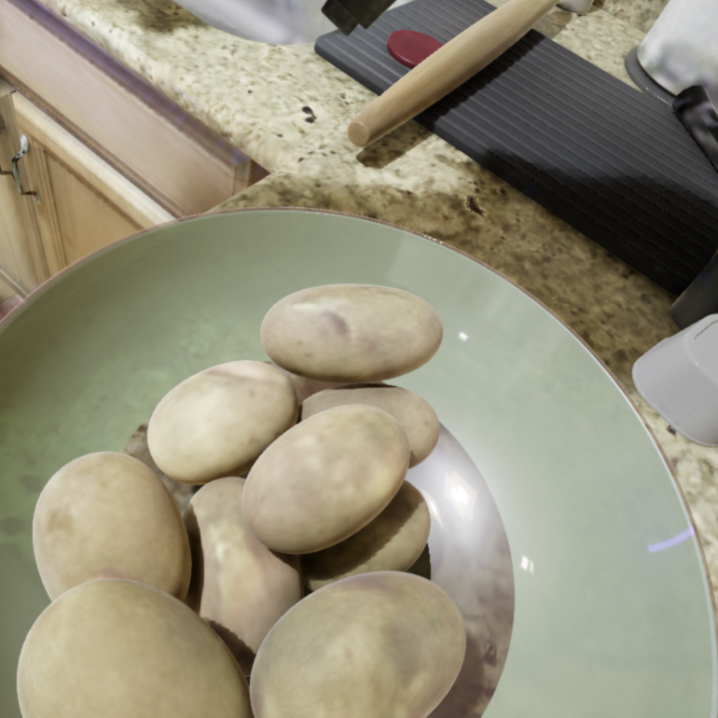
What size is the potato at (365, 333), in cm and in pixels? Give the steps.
Physical size ≈ 9.0 cm
Endpoints: (260, 333), (442, 333)
Apparent size = 442 - 260 = 182 px
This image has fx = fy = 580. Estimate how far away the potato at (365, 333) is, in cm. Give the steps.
Depth = focal length · physical size / apparent size = 580 · 9.0 / 182 = 28.7 cm
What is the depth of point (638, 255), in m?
0.488
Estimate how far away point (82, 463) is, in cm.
21.6
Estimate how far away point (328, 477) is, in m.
0.224
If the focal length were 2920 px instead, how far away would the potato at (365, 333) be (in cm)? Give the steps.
Depth = focal length · physical size / apparent size = 2920 · 9.0 / 182 = 144.4 cm
